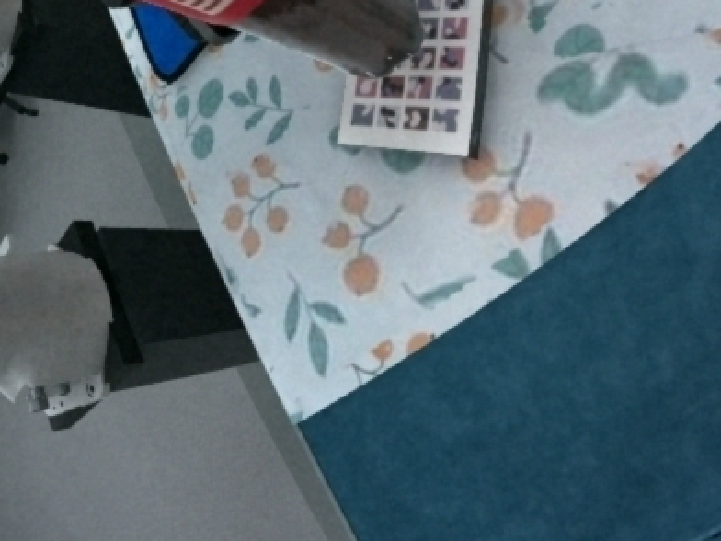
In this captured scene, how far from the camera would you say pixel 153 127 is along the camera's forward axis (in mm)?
1594

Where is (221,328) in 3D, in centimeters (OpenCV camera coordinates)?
(-15.3, 6.6, 60.7)

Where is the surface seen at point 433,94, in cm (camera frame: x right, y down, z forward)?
(4.5, -10.5, 32.5)

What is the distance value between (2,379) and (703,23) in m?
0.617

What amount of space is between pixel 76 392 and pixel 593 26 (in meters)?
0.579

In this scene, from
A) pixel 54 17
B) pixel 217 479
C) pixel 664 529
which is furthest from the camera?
pixel 217 479

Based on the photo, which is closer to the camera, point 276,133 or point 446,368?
point 446,368

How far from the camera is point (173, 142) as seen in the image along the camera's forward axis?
1.571ft

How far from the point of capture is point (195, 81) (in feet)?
1.508

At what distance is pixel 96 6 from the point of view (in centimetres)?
77.6

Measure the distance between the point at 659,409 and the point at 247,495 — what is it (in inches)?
53.63

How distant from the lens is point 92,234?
1.799 feet

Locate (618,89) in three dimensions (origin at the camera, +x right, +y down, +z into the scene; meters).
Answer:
(0.148, -0.097, 0.282)

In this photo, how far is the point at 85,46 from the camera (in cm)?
73.1

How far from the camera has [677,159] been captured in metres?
0.269

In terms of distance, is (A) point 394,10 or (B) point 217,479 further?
(B) point 217,479

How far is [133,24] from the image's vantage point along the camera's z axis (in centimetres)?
51.1

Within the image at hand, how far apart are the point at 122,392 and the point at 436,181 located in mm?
1688

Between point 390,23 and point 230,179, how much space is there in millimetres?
235

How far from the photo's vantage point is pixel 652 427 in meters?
0.284

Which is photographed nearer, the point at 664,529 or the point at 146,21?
the point at 664,529

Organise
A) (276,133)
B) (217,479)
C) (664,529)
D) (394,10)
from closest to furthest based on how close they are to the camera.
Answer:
(394,10), (664,529), (276,133), (217,479)

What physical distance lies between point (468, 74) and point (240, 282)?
0.786ft
